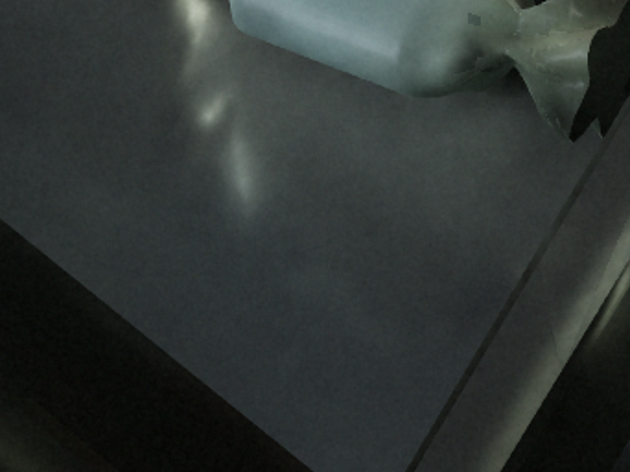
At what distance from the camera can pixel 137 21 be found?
573 millimetres

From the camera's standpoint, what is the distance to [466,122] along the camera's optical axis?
0.541 metres

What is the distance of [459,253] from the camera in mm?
543

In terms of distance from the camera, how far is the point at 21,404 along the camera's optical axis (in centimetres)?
52.8

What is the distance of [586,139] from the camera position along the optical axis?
0.530m

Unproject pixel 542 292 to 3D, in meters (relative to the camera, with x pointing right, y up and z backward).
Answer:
(0.035, -0.009, -0.478)

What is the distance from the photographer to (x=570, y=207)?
47.5 centimetres

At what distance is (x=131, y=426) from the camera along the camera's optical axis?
0.539 metres

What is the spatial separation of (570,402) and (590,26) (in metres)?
0.069

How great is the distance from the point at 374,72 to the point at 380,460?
0.247ft

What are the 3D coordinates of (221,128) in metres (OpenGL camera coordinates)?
(-0.017, 0.020, -0.566)

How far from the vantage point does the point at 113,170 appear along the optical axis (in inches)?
22.76

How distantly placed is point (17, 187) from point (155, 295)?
3.7cm

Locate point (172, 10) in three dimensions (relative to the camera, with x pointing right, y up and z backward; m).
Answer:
(-0.026, 0.042, -0.569)

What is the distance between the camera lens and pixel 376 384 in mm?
553
